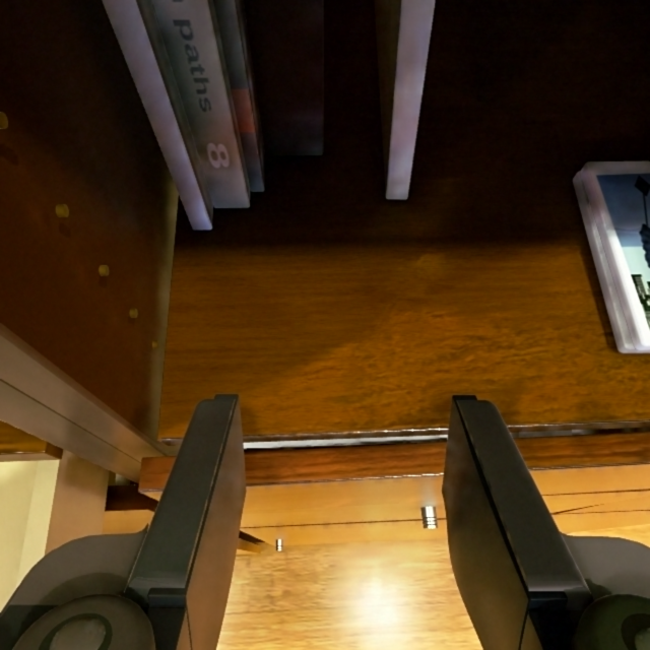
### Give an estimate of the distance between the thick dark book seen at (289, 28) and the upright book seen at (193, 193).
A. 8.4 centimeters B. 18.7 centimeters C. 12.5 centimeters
A

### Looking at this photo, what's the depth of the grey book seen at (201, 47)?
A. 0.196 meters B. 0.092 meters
A

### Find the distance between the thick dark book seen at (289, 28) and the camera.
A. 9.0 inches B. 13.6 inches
A

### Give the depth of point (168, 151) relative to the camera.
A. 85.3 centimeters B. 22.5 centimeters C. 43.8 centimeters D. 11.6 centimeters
B

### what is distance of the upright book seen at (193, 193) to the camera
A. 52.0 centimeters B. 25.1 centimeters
B

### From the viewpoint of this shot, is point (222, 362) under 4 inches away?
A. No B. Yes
A

